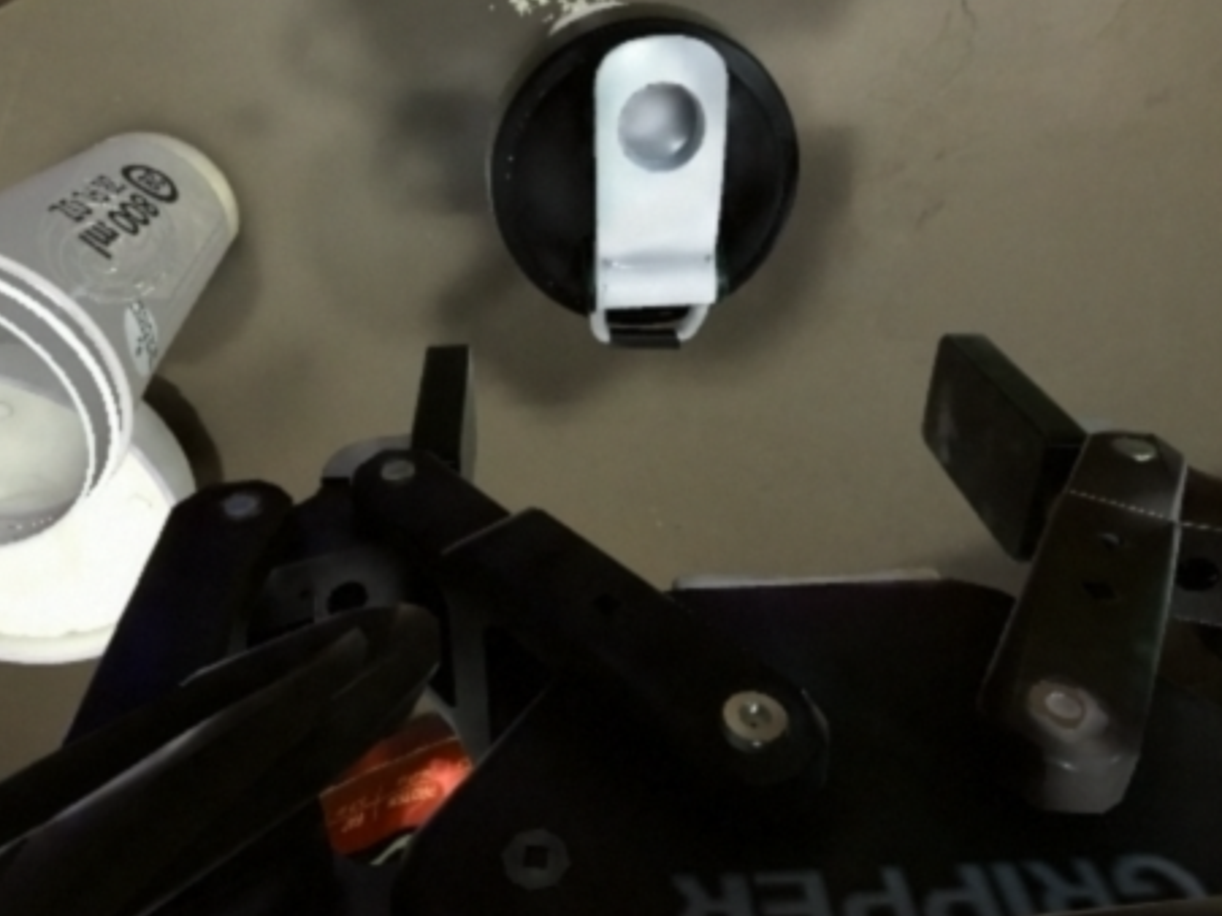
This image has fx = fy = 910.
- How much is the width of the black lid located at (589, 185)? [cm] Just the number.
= 9.2
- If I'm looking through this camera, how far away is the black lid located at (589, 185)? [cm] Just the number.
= 25.6
